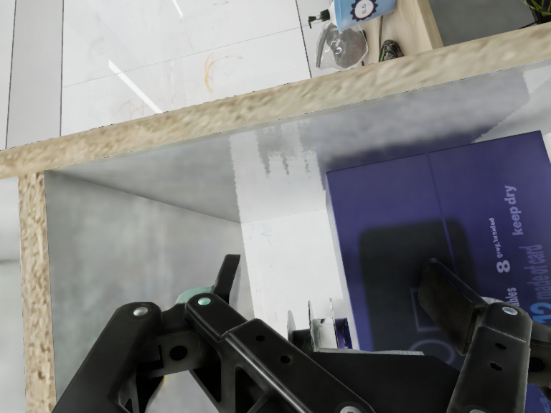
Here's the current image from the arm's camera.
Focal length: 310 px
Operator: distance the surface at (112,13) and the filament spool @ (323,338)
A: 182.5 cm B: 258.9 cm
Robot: A: 182.5 cm
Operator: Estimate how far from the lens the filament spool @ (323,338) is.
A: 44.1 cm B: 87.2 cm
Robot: B: 87.2 cm
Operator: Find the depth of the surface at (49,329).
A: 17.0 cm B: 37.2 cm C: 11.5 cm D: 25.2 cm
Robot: C: 11.5 cm
